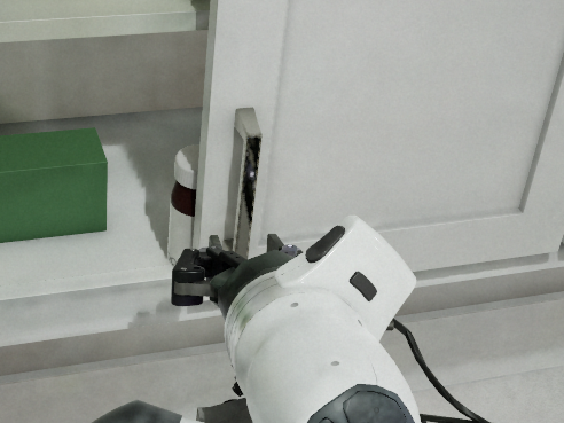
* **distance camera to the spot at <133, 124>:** 46 inches
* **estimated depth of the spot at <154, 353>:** 56 inches
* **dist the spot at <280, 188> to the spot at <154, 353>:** 23 inches
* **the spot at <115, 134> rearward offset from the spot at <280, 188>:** 9 inches
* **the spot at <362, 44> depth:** 34 inches
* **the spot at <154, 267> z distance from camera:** 38 inches
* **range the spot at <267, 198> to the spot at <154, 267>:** 5 inches
